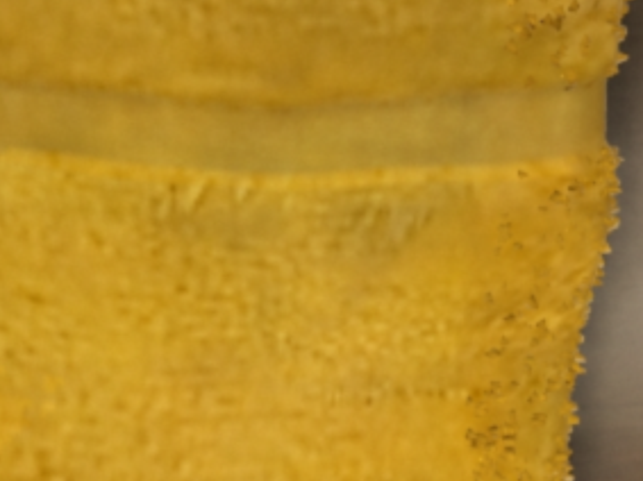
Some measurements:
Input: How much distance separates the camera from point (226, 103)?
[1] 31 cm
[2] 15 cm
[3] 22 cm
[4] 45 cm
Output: [2] 15 cm
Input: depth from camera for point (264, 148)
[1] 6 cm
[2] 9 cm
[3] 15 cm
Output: [3] 15 cm
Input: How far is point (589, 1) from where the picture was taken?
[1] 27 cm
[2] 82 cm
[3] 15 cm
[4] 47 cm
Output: [3] 15 cm
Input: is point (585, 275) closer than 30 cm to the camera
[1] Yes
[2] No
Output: [1] Yes
